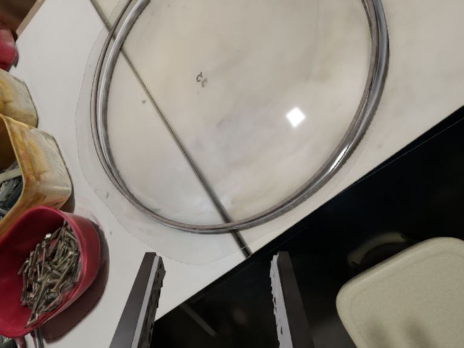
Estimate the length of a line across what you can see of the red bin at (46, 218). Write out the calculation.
True size ~ 14.9 cm
Edge pixels: (50, 207), (50, 318)
Apparent size = 318 - 207 = 111 px
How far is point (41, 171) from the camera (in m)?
0.382
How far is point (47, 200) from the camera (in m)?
0.385
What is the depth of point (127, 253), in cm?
35.5
